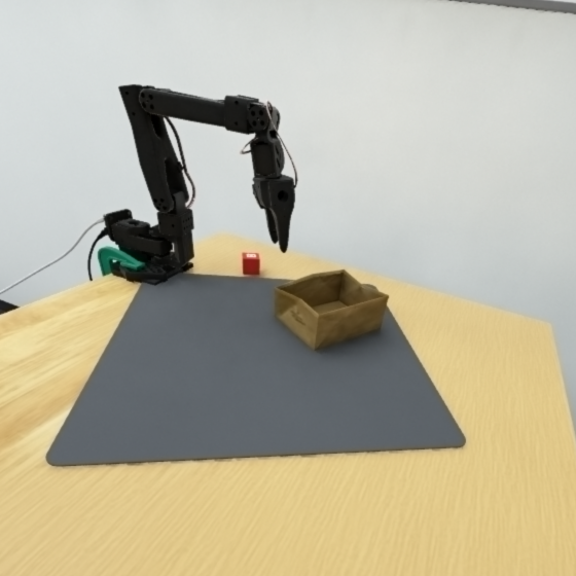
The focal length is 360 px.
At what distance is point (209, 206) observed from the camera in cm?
114.4

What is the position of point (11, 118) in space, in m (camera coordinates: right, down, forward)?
(-0.817, -0.459, 1.387)

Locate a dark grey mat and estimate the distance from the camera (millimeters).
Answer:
(191,370), 416 millimeters

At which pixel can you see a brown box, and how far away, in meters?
[351, 307], 0.471 meters

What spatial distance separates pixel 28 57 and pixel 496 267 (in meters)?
1.361

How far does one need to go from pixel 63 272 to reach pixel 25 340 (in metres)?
1.260

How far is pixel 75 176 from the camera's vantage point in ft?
4.433

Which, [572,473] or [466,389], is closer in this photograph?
[572,473]

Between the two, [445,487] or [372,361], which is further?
[372,361]

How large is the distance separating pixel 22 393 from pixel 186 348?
6.40 inches

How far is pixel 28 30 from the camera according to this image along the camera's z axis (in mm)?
1229

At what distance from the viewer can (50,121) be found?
4.309ft

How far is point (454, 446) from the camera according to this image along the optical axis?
0.321 meters

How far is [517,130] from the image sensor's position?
0.734m

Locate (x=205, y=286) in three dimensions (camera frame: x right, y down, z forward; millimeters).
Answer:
(-125, 15, 617)

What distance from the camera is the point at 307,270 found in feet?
2.375

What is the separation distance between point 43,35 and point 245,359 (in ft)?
3.850

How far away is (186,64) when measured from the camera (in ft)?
3.399

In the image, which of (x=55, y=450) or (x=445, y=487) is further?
(x=55, y=450)
